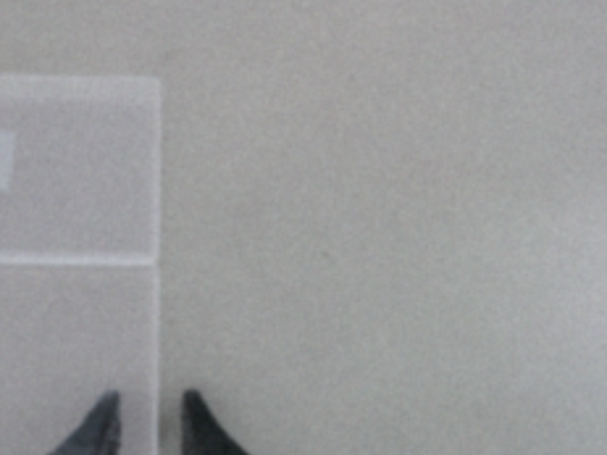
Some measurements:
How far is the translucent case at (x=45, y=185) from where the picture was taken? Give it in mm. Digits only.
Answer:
170
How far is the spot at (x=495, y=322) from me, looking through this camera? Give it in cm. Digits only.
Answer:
23.1
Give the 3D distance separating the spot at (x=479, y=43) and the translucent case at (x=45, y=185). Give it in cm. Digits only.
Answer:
25.2
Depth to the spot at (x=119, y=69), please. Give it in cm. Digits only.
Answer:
20.5
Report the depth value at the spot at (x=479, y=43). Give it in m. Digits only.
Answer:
0.286
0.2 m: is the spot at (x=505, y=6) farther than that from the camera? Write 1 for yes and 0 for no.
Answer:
1
